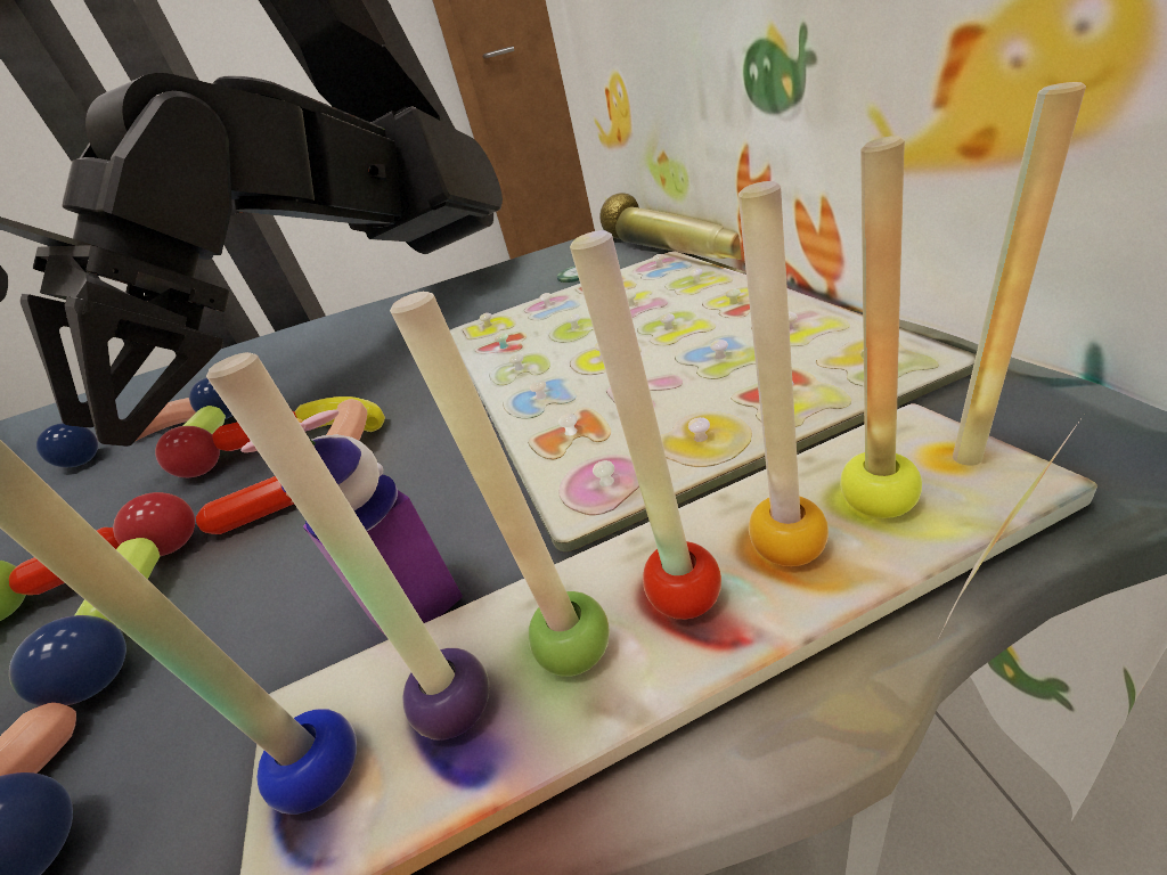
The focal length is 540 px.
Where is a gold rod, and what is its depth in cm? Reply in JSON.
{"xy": [614, 215], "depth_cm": 58.1}
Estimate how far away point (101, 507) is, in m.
0.368
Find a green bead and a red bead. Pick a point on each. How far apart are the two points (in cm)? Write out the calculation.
Green bead: pixel (584, 636), depth ~ 16.9 cm
Red bead: pixel (678, 598), depth ~ 17.5 cm
Difference in the image plane ~ 3.2 cm
Depth difference = 17.5 - 16.9 = 0.6 cm
Distance = sqrt(difference in the image plane**2 + depth difference**2) = sqrt(3.2**2 + 0.6**2) = 3.3 cm
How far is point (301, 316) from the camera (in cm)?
68.6
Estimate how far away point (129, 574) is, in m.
0.117
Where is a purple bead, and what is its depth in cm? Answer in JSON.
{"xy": [460, 696], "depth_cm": 16.2}
